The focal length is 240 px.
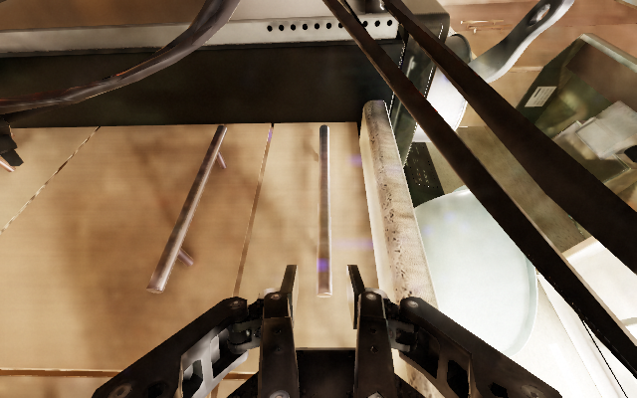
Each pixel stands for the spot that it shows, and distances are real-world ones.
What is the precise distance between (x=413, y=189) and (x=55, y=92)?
0.86 meters

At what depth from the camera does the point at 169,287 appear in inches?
8.73

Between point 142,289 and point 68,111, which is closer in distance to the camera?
point 142,289

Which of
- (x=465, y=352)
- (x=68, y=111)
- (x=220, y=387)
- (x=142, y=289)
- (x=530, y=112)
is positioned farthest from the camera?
(x=530, y=112)

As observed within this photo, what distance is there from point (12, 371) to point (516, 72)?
1.53 m

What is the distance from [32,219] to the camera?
0.900 ft

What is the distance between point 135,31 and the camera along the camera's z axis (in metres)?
0.29

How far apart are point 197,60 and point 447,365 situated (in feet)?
1.23

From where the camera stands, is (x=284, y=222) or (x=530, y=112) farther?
(x=530, y=112)

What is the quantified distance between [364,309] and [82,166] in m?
0.41

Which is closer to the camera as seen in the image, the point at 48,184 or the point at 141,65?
the point at 141,65

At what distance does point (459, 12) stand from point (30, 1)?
184.5 centimetres

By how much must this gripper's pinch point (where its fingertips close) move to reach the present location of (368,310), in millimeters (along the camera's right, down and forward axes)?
(20, -4, -58)

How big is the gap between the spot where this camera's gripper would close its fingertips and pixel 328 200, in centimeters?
8.5

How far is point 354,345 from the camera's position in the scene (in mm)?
189

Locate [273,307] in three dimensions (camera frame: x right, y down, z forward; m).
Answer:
(-0.021, 0.050, 0.110)

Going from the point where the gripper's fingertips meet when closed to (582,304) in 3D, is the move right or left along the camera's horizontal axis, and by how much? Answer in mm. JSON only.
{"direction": "right", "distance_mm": 30}

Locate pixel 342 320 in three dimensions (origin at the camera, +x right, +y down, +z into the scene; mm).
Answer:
(20, 101, 200)

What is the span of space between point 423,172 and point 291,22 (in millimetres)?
775

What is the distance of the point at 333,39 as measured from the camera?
28.7cm

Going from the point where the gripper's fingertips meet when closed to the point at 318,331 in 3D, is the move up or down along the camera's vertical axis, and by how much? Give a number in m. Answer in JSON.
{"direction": "down", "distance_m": 0.054}

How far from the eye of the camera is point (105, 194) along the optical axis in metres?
0.29

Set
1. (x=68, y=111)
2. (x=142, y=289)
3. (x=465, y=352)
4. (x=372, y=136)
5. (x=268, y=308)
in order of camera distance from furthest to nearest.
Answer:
(x=68, y=111), (x=372, y=136), (x=142, y=289), (x=268, y=308), (x=465, y=352)

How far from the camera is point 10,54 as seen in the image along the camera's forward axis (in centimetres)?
31.2

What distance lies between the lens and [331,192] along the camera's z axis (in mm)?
284

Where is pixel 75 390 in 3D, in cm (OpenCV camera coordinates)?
(-17.9, 14.1, 17.8)

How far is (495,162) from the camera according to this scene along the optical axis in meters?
1.09
